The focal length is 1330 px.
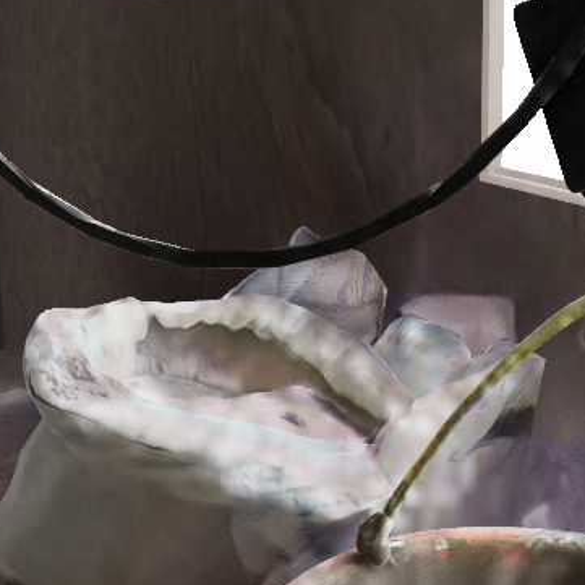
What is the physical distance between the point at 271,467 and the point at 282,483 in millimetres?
14

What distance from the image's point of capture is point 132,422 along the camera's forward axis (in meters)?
0.91

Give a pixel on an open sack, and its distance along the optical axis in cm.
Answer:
[145,483], 92.6 cm

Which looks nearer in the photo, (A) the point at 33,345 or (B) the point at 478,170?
(B) the point at 478,170

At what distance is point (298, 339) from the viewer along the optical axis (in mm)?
1110

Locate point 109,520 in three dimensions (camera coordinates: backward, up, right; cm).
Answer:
(-97.2, -16.8, -13.5)

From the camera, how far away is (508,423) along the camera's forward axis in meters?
1.03

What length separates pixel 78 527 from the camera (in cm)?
99.7

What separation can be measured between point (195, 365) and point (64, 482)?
18.0 centimetres

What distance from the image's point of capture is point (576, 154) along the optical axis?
1.308ft

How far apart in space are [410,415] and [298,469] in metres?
0.13

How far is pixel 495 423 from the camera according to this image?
1.02 metres

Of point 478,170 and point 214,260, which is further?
point 214,260

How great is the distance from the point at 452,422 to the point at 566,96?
1.099ft

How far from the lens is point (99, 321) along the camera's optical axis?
1.04 metres

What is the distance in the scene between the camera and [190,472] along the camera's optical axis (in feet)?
2.97

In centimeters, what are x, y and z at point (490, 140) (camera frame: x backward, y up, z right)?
(-39.8, 4.5, 5.9)

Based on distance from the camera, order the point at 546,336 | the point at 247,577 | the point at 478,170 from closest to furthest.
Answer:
the point at 478,170
the point at 546,336
the point at 247,577
